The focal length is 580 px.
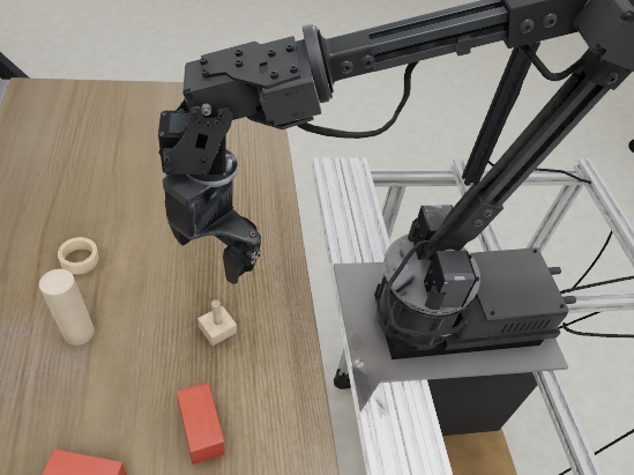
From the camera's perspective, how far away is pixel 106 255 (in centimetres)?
66.9

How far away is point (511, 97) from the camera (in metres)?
0.722

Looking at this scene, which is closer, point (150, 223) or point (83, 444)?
point (83, 444)

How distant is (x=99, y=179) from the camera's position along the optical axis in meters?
0.748

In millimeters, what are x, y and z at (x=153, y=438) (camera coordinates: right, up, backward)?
(-152, -187, -537)

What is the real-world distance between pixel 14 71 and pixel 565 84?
0.782 meters

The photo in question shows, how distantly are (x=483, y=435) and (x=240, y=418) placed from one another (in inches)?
29.89

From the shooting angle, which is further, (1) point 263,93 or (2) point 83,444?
(2) point 83,444

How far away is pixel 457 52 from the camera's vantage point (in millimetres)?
367

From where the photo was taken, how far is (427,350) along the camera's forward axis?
61.8 centimetres

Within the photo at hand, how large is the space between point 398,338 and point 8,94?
65.7 centimetres

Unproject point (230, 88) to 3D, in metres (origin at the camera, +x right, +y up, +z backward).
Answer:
(-0.054, 0.093, -0.364)

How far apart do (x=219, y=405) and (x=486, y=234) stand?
41.9cm

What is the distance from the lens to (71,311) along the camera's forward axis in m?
0.548

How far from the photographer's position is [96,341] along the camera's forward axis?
596mm

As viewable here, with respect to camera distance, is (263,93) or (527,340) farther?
(527,340)

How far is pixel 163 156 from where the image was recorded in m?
0.397
